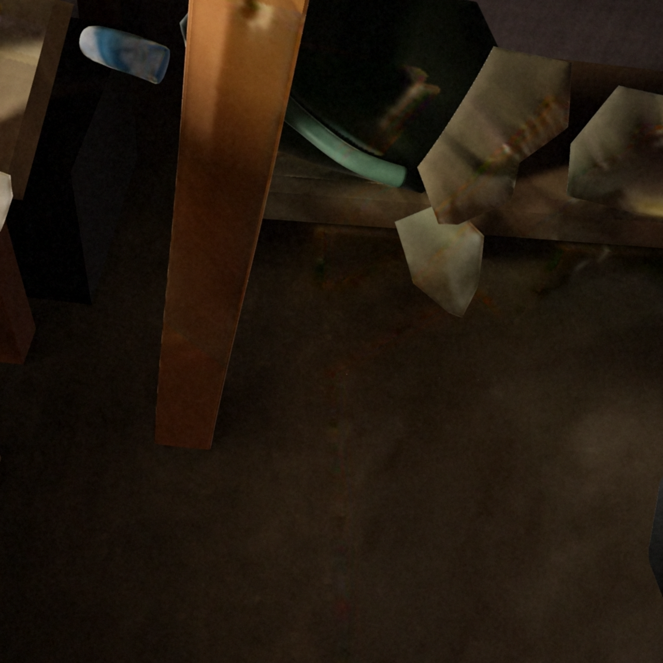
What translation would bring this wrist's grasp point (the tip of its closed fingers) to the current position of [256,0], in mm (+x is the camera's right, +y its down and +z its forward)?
(-30, -173, 213)

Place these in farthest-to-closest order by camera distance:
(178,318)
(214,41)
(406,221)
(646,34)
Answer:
1. (646,34)
2. (406,221)
3. (178,318)
4. (214,41)

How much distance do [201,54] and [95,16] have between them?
2.219 ft

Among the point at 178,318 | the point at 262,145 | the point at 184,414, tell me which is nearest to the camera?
the point at 262,145

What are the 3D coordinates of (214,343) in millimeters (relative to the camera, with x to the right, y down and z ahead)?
(-87, 9, 527)

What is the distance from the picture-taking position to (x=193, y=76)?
0.346 meters

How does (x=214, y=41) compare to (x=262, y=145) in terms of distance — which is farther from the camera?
(x=262, y=145)

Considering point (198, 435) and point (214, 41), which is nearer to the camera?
point (214, 41)

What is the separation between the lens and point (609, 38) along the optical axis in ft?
3.207

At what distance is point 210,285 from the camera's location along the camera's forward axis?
0.474 m

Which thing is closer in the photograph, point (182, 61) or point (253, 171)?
point (253, 171)

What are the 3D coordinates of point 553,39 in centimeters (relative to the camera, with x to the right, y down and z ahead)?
(30.8, -40.4, 98.0)

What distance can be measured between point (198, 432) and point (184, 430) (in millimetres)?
12

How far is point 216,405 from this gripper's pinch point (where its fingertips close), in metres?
0.510

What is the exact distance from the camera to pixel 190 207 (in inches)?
16.40

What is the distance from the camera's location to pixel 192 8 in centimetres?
31.8

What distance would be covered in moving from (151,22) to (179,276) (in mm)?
655

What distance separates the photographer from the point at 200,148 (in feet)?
1.250

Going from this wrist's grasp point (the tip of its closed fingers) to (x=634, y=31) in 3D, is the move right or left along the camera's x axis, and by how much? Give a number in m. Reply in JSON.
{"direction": "right", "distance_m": 0.418}

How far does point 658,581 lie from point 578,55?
103.8 cm

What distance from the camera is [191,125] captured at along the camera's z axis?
369mm

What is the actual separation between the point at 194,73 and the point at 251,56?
0.030 metres

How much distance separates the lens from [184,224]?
42.8cm

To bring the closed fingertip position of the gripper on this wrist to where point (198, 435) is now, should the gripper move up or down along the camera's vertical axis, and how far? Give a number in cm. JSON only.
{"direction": "down", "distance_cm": 6.8}

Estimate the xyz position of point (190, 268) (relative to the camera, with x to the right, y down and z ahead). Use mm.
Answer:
(-92, -41, 460)

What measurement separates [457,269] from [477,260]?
0.069ft

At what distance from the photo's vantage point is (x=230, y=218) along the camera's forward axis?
16.65 inches
